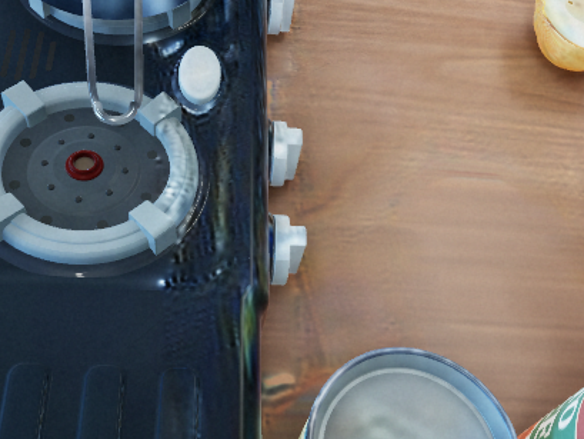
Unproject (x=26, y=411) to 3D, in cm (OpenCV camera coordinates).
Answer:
(-8.1, 5.8, 22.1)

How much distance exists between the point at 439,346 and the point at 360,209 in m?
0.071

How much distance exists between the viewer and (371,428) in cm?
22.8

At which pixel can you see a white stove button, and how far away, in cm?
[204, 82], 30.3 cm

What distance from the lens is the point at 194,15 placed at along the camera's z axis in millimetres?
327

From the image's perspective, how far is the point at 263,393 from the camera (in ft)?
0.920

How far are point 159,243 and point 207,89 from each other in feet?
0.251

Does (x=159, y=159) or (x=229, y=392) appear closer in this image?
(x=229, y=392)

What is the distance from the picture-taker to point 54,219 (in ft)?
0.856

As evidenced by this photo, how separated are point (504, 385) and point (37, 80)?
0.732 feet

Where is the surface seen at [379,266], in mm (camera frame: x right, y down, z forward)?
(38, 20, 319)

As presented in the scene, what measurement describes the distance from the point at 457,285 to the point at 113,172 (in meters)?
0.152

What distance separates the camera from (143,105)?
0.286 m

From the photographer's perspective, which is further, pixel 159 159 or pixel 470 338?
pixel 470 338

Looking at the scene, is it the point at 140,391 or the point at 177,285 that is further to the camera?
the point at 177,285

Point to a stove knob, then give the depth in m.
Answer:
[294,239], 0.284 m

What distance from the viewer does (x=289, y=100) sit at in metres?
0.363

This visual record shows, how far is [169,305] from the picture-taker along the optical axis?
24.8cm

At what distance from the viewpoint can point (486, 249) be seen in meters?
0.331
